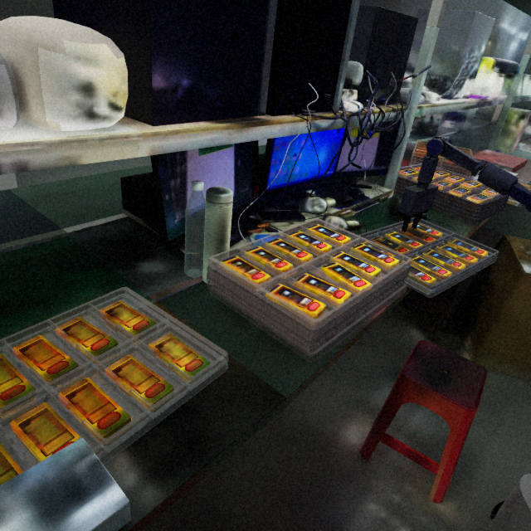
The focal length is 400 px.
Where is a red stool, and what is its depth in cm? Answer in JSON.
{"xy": [432, 388], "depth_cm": 136.5}
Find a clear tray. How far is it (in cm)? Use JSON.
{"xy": [446, 236], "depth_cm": 147.9}
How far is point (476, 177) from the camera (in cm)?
228.0
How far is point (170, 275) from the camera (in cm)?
112.4
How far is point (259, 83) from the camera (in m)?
1.083
